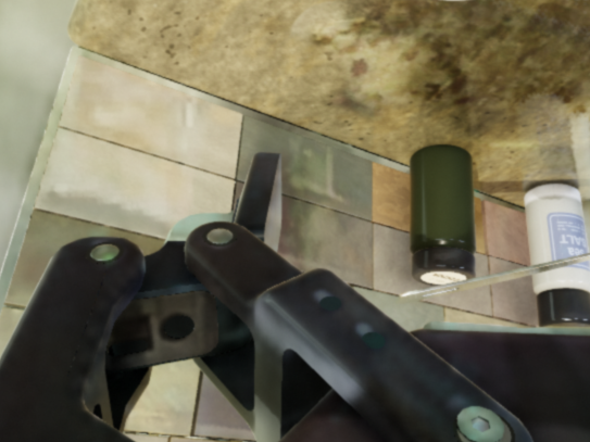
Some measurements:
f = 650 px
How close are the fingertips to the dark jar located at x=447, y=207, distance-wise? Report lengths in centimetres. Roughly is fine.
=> 26
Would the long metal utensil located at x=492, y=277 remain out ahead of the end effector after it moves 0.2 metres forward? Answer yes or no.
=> no
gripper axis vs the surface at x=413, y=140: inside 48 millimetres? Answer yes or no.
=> no
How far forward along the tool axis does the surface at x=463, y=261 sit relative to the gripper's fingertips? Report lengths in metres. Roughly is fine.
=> 0.19
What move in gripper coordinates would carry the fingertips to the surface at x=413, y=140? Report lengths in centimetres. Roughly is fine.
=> 2 to the right, 10 down and 26 forward
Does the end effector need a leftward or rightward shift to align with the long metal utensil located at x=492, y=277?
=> right
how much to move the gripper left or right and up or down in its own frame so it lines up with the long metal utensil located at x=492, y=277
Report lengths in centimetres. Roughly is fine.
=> 6 to the right and 14 down
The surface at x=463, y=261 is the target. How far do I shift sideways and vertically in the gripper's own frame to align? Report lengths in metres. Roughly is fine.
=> 0.05 to the right and 0.15 down
